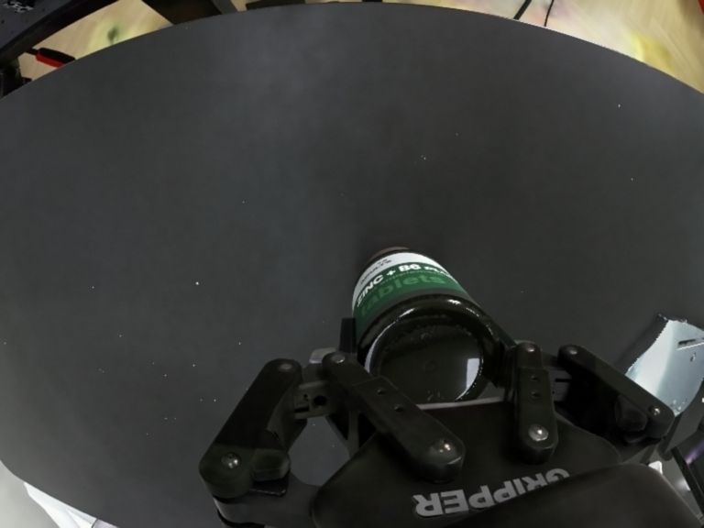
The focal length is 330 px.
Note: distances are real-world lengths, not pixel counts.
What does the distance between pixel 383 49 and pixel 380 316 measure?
184 mm

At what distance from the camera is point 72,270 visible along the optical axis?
240mm

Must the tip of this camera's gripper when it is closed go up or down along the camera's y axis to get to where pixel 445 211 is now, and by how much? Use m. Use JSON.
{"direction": "up", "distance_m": 0.071}

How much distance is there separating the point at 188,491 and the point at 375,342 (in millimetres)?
382

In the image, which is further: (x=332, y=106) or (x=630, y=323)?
(x=630, y=323)

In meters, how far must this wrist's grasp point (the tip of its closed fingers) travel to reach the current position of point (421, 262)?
0.04

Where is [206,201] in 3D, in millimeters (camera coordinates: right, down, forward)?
(-106, -46, 226)

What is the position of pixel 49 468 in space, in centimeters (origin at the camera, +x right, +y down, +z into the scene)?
(-53.3, 36.1, 33.4)

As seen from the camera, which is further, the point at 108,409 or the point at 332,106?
the point at 108,409

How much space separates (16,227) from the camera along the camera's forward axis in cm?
22.7

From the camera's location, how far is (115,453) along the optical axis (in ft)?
0.99

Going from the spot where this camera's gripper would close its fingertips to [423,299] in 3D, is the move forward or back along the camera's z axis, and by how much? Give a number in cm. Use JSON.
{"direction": "back", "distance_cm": 4.5}

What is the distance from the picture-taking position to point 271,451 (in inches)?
2.81

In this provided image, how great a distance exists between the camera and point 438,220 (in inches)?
9.10

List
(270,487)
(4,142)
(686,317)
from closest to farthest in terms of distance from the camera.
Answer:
(270,487) < (4,142) < (686,317)

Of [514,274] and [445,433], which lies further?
[514,274]

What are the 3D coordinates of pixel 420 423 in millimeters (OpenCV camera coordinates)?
(17, 40, 75)

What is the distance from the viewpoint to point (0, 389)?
29.0 centimetres

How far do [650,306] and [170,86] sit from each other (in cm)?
48.9

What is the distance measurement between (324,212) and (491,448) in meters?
0.19

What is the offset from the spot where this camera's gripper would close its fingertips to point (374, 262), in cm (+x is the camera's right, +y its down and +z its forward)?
(-1.9, -3.5, 2.7)

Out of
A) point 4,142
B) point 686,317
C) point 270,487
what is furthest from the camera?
point 686,317

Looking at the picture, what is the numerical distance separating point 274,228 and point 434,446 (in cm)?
19.3

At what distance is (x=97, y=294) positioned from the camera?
0.25m

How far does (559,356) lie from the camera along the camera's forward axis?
113mm

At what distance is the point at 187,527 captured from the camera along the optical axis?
34.3 centimetres

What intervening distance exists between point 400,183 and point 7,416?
27.51 inches
